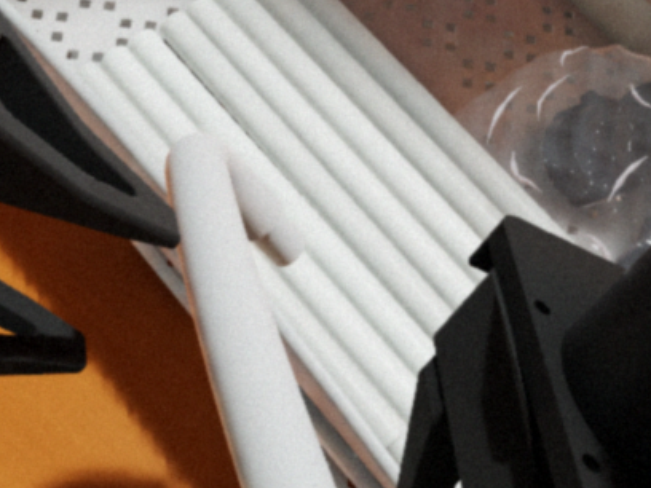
relative depth the white pole @ (303,123) wrt the surface at (265,393) (m): 0.273
relative depth the surface at (318,174) wrt the surface at (5,69) (m): 0.269
relative depth the surface at (573,43) wrt the surface at (302,423) (m): 0.337
relative depth the surface at (43,51) wrt the surface at (181,173) (m): 0.164
